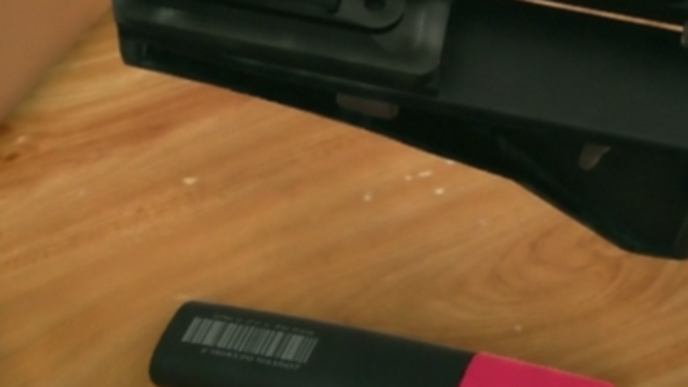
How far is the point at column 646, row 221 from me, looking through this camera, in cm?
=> Roughly 38.0 cm from the viewpoint.
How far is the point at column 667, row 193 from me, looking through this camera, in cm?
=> Roughly 36.8 cm from the viewpoint.
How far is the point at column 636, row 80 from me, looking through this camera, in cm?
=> Roughly 31.7 cm from the viewpoint.
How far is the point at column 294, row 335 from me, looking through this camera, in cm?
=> Roughly 47.4 cm from the viewpoint.
